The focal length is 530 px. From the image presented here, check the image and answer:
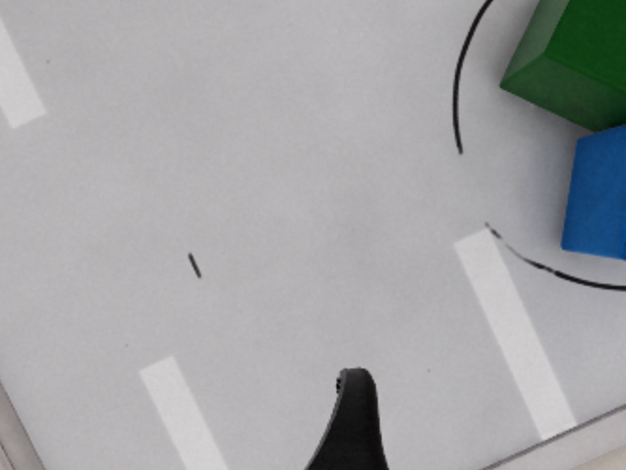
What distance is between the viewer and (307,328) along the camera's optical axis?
0.231 meters

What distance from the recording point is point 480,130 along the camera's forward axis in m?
0.226

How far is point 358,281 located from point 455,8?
0.399 feet

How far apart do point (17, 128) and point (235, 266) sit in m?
0.110

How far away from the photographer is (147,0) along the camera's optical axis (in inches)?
8.90

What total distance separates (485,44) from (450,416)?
16.0cm

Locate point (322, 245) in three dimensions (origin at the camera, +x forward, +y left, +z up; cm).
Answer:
(22.9, -0.4, -0.5)

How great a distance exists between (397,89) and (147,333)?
15.0 centimetres

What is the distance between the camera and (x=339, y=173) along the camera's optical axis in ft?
0.748

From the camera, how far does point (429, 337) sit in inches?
9.07

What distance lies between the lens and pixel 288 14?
0.225 metres

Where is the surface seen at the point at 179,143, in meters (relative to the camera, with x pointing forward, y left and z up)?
(0.229, 0.057, 0.039)

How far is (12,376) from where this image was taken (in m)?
0.234

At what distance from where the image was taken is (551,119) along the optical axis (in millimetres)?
225
